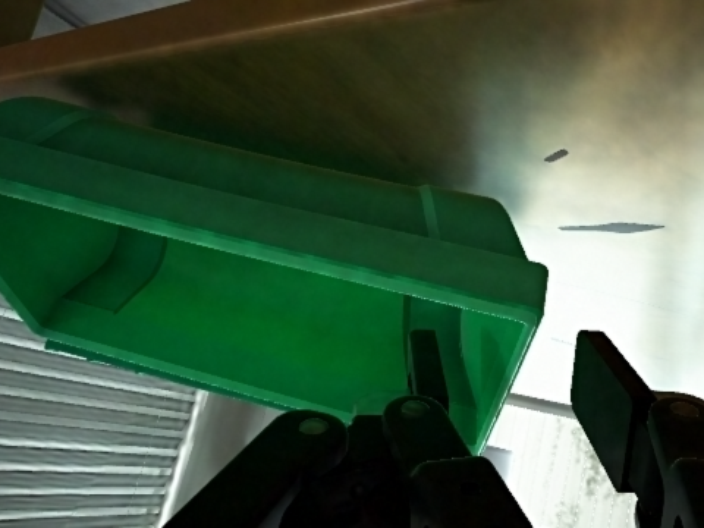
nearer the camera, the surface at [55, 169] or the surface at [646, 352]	The surface at [55, 169].
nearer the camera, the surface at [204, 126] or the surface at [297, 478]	The surface at [297, 478].
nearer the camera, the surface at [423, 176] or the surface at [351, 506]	The surface at [351, 506].
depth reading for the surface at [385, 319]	19.4 cm.
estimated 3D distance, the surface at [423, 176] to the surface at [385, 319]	5.4 cm.
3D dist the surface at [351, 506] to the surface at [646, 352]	22.4 cm.
